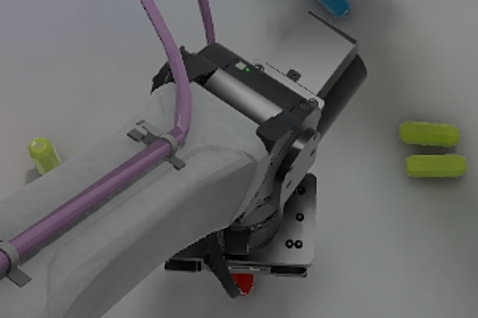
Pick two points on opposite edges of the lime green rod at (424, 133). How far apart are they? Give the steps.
True size ≈ 5.3 cm
Edges: (399, 131), (458, 136)
Apparent size = √((458 − 399)² + (136 − 131)²) = 59 px
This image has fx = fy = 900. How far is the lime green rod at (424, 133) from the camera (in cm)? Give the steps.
Depth = focal length × true size / apparent size = 900 × 5.3 / 59 = 80.8 cm
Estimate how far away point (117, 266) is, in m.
0.333
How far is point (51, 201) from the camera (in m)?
0.327
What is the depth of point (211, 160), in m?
0.390
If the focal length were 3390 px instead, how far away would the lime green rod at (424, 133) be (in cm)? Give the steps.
Depth = focal length × true size / apparent size = 3390 × 5.3 / 59 = 304.5 cm
